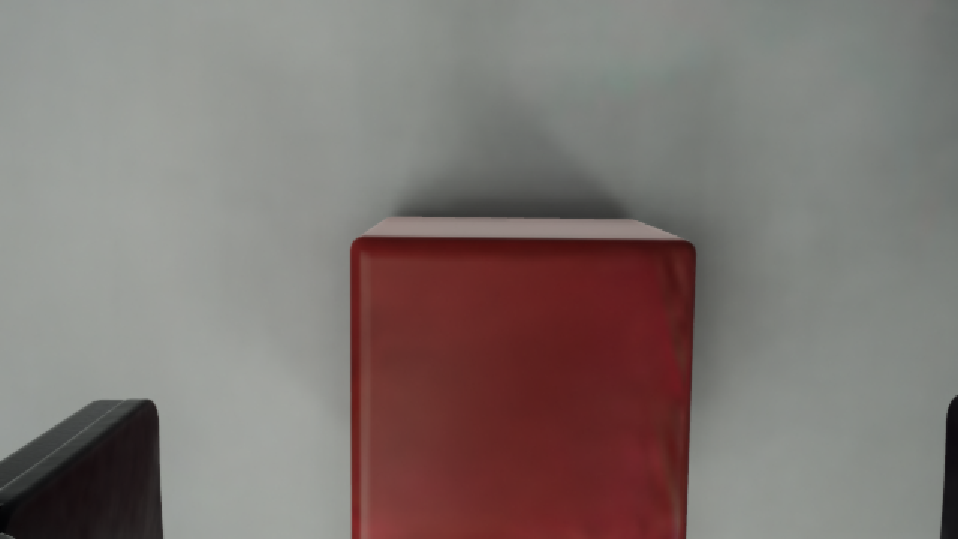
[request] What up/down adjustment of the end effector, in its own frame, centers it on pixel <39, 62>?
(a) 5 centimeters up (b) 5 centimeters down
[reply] a
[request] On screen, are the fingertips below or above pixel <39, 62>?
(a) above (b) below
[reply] b
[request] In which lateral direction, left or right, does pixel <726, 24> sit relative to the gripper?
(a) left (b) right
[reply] b
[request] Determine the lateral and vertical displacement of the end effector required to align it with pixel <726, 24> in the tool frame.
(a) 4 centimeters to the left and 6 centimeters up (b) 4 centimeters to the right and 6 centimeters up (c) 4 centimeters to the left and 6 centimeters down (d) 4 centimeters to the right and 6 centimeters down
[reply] b
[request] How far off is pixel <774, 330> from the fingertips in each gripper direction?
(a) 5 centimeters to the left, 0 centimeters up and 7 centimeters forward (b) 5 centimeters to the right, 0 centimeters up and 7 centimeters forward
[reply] b
